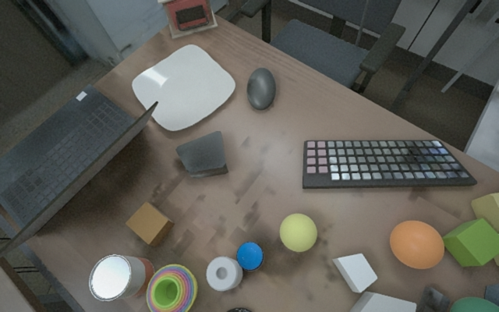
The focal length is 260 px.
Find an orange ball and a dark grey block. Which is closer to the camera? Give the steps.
Orange ball: pixel (421, 254), depth ≈ 41.0 cm
Dark grey block: pixel (210, 147), depth ≈ 54.4 cm
Compare the depths: 41.0 < 54.4
Closer to the camera: orange ball
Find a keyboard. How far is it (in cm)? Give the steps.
Location: (391, 156)
Edges: (303, 164), (460, 163)
Span in the image = √((460 − 303)² + (164 − 163)²) = 157 px
Real span ≈ 31.0 cm
Distance from the camera = focal length × real span / span in the image = 260 × 31.0 / 157 = 51.3 cm
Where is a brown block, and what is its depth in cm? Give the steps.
Location: (147, 218)
Edges: (136, 211), (165, 237)
Span in the image = √((165 − 136)² + (237 − 211)²) = 39 px
Real span ≈ 7.3 cm
Distance from the camera = focal length × real span / span in the image = 260 × 7.3 / 39 = 48.7 cm
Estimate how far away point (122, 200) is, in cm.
55.1
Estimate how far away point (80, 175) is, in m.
0.38
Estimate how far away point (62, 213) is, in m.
0.55
